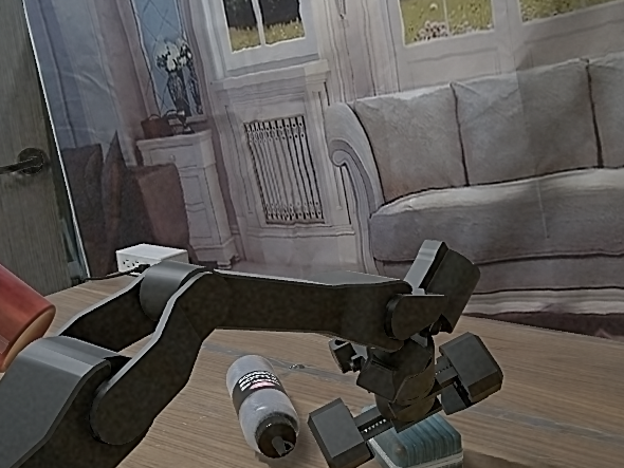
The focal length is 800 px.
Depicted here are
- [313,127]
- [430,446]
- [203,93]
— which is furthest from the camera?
[203,93]

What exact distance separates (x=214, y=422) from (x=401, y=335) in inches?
17.29

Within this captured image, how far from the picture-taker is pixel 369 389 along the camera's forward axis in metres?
0.637

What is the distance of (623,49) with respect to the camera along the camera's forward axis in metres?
1.006

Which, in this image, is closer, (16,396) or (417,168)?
(16,396)

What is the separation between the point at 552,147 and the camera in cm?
108.0

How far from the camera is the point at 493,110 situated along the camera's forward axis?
1.090 meters

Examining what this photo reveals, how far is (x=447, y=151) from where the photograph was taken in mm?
1156

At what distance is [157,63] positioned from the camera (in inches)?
59.76

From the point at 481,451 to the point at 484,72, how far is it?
1.694 ft

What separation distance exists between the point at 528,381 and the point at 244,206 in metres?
0.679

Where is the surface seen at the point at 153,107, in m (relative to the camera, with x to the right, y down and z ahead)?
(-0.303, -0.244, 1.566)

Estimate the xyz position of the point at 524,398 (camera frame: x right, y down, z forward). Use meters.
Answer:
(0.257, 0.200, 0.949)

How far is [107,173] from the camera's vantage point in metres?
1.728

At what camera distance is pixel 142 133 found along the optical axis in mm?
1608

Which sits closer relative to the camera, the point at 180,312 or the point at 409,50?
the point at 180,312

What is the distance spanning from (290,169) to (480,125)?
1.282 feet
